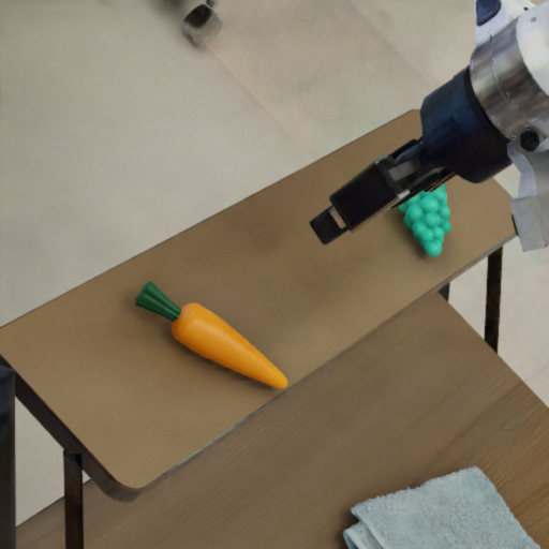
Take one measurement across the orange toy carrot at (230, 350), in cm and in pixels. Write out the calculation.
True size ≈ 12.9 cm
Endpoints: (140, 290), (286, 387)
Size in pixels = √((286 − 140)² + (387 − 290)²) = 175 px
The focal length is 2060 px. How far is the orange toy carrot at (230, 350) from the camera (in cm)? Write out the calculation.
Depth = focal length × true size ÷ size in pixels = 2060 × 12.9 ÷ 175 = 151.9 cm
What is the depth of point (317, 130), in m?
3.296
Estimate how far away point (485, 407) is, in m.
1.853
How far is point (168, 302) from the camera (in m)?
1.461
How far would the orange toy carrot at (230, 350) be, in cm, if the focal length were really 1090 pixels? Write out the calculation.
Depth = focal length × true size ÷ size in pixels = 1090 × 12.9 ÷ 175 = 80.3 cm
